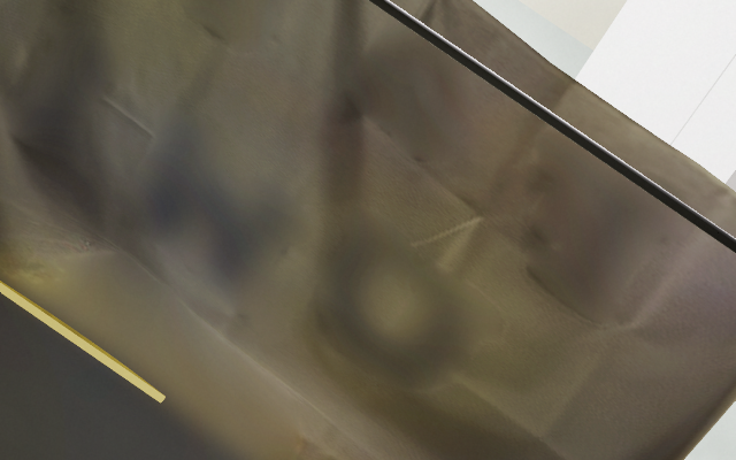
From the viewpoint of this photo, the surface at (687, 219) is 3.5 m away.
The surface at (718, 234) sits 3.5 m from the camera.
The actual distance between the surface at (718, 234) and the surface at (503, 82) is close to 0.5 m.
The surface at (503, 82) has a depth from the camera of 3.5 m.
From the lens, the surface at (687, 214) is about 3.5 m away.
